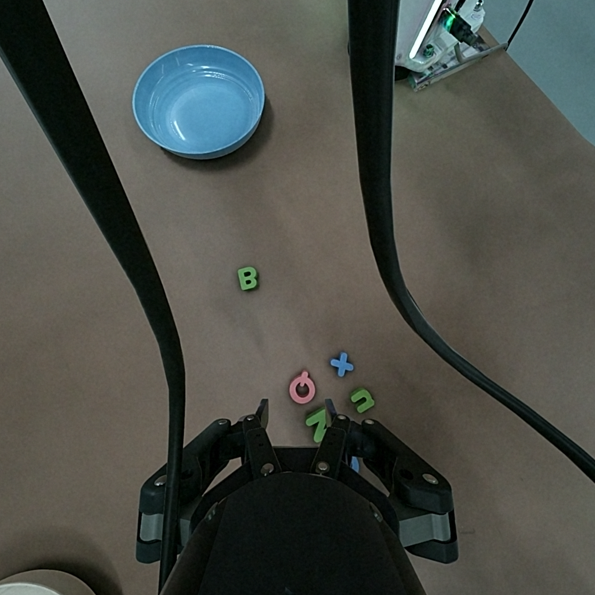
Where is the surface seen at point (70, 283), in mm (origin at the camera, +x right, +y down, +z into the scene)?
(-327, -20, 252)

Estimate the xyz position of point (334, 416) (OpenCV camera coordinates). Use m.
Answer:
(0.030, 0.096, 0.142)

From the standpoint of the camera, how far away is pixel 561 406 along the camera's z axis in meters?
0.24

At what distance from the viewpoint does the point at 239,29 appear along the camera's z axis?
32.3 centimetres

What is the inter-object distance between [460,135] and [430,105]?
0.07 metres

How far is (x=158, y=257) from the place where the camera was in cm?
25.9

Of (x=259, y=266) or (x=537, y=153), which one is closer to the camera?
(x=259, y=266)

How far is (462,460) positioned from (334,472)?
0.896 ft

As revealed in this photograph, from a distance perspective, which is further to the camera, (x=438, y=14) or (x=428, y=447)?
(x=438, y=14)

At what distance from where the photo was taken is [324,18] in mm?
329

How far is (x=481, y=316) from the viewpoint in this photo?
252 millimetres

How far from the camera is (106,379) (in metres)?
0.23

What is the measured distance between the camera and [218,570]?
0.04 metres

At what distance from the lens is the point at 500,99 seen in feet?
1.01

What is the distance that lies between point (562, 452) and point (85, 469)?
16.57 inches

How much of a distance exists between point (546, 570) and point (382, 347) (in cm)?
31.0

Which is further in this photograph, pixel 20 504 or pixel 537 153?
pixel 537 153
